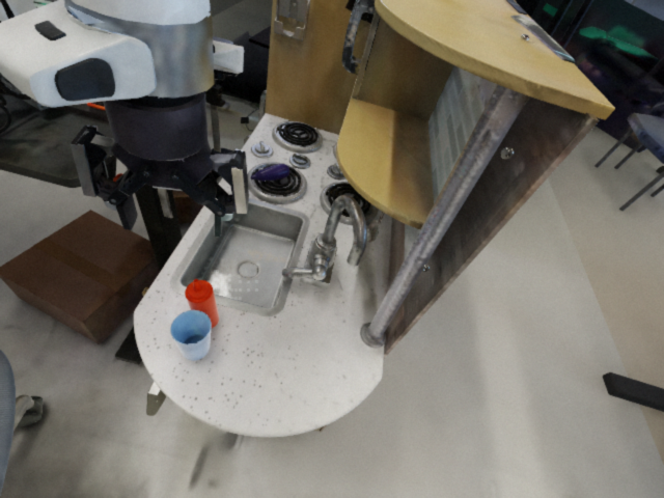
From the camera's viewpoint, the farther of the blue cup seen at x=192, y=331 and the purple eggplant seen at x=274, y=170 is the purple eggplant.
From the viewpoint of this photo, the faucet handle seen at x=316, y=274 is 54 cm away.
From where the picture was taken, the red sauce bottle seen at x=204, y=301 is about 43 cm away.
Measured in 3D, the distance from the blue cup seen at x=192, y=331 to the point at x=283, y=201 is 33 cm.
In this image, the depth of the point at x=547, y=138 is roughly 26 cm.
